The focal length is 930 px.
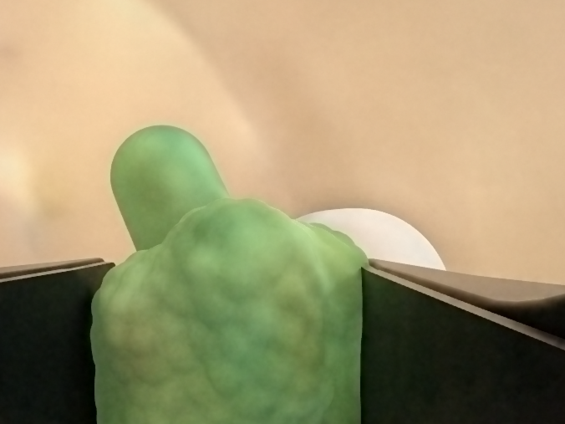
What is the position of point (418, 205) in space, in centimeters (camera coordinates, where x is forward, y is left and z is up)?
(16.2, -2.4, 0.1)

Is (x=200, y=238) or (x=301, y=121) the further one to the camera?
(x=301, y=121)

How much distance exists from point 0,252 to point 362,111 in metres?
0.07

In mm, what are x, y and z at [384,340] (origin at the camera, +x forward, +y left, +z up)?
(76, -8, -11)

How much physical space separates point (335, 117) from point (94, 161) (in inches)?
1.67

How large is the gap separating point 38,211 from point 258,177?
1.51 inches

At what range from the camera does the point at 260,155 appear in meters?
0.16

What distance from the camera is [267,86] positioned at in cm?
16.1

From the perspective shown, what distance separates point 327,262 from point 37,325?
28 mm

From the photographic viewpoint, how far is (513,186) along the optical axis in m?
0.16

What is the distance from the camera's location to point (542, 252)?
0.533ft

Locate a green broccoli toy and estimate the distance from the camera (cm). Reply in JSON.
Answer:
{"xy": [230, 390], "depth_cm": 8.5}

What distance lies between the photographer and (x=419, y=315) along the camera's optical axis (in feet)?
0.19

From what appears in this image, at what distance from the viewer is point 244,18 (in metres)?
0.16

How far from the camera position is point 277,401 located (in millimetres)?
86

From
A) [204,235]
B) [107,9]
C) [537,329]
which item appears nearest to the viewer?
[537,329]

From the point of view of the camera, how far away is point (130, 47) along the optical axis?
0.525 feet

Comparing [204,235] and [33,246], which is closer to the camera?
[204,235]
